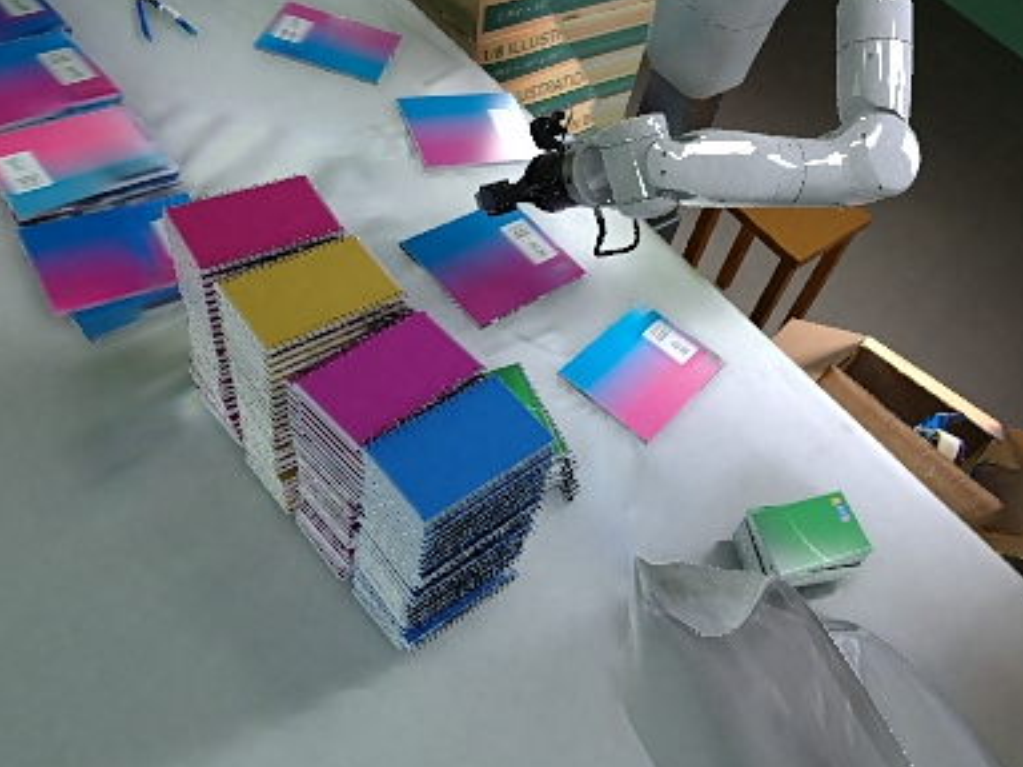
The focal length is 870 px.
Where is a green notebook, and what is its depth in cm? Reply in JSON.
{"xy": [789, 544], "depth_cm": 98.6}
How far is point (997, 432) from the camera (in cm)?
136.6
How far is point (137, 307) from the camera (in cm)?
102.5
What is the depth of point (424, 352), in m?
0.74
